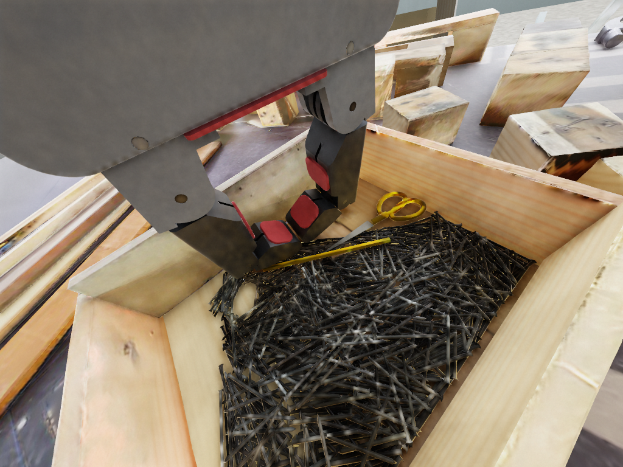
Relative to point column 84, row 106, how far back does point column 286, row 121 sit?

Roughly 18.4 inches.

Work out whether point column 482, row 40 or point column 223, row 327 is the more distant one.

Point column 482, row 40.

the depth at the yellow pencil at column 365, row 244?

Roughly 8.3 inches.

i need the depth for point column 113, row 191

Roughly 17.1 inches.

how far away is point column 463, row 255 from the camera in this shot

Roughly 7.4 inches.

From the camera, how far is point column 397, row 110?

Roughly 12.5 inches.

